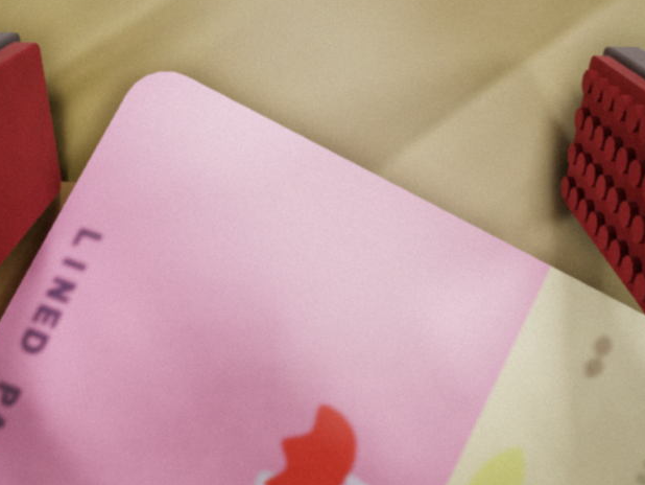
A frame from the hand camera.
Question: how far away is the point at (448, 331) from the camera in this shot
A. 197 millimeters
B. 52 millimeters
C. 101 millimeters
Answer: C. 101 millimeters

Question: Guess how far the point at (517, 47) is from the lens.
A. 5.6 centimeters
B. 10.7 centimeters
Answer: B. 10.7 centimeters

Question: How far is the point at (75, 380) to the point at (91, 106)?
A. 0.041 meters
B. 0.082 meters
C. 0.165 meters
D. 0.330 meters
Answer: A. 0.041 meters

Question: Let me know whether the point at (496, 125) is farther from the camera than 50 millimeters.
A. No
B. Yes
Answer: B. Yes

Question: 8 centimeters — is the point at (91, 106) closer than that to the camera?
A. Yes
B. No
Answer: B. No

